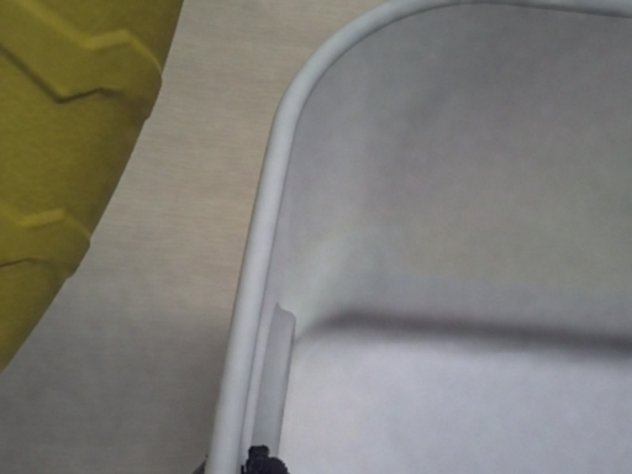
- less depth (the spot at (617, 305) vs the spot at (53, 88)): The spot at (53, 88).
- measured depth of the spot at (611, 440): 227 mm.
- depth to the spot at (304, 114): 105 mm.
- the spot at (506, 447) z-depth: 222 mm.
- Euclidean the spot at (506, 447)–the spot at (53, 88): 192 mm.
- the spot at (183, 100) camera distance: 268 mm.
- depth at the spot at (578, 204): 170 mm.
